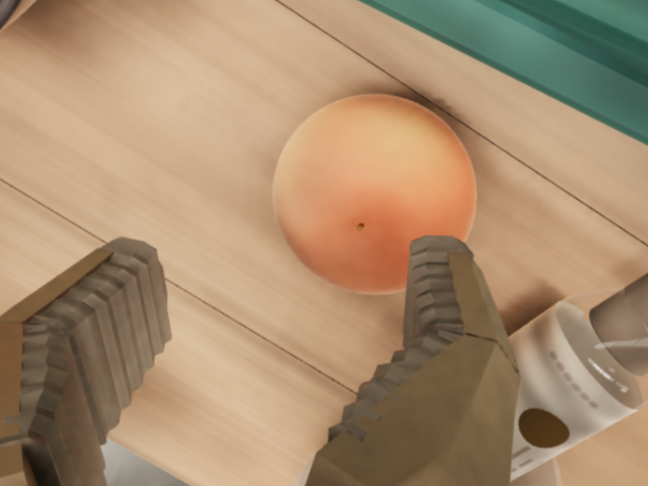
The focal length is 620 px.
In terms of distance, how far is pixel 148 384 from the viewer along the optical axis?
359 millimetres

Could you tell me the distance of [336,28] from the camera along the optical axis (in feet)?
0.743

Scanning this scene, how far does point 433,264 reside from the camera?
0.502 feet

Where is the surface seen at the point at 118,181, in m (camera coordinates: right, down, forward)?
(-0.095, -0.028, 0.287)

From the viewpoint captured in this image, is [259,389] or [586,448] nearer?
[586,448]

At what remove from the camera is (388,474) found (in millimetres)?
93

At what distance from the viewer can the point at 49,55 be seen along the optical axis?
0.260 meters

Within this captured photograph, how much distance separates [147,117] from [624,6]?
185 millimetres

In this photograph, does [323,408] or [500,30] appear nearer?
[500,30]

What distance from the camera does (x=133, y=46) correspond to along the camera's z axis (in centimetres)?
24.9

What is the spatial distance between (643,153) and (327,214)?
11.9cm

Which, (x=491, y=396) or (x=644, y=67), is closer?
(x=491, y=396)

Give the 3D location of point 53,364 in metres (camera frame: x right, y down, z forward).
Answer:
(-0.052, 0.023, 0.120)

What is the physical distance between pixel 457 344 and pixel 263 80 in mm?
156

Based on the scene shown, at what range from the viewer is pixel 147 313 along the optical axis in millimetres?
168

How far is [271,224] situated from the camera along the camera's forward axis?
0.279 meters

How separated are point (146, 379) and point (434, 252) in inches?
9.82
